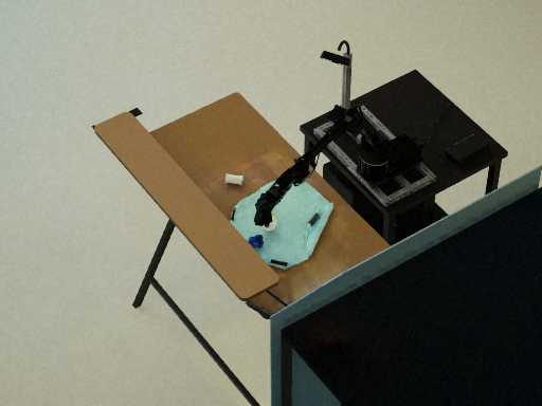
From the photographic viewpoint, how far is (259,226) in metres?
4.45

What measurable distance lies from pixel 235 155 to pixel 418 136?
0.60 meters

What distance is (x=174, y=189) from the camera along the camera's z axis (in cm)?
437.5

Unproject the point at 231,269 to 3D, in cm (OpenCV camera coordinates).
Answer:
(-10.9, 18.1, 417.2)

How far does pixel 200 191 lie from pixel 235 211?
6.27 inches

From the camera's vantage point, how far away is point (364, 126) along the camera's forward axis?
4.33 metres

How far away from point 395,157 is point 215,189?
0.56 meters

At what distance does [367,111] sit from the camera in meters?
4.86

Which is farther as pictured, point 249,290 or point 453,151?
point 453,151

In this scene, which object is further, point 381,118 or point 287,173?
point 381,118

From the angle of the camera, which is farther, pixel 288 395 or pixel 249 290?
pixel 288 395

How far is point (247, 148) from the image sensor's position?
466.7 cm

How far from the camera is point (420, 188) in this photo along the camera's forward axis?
4660 mm

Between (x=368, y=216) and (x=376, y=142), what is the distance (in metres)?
0.51

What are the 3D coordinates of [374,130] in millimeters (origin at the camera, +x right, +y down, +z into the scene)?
(328, -230, 4837)

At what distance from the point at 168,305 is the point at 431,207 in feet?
3.12

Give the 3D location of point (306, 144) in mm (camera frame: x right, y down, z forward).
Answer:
(114, -189, 4897)

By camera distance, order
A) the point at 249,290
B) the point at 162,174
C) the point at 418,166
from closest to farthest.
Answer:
the point at 249,290
the point at 162,174
the point at 418,166

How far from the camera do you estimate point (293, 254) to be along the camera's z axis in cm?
437.2

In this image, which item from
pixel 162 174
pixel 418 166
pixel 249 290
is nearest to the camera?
pixel 249 290

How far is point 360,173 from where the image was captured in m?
4.64

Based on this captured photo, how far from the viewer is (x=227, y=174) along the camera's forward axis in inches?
179.20

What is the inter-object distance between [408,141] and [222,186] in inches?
23.44
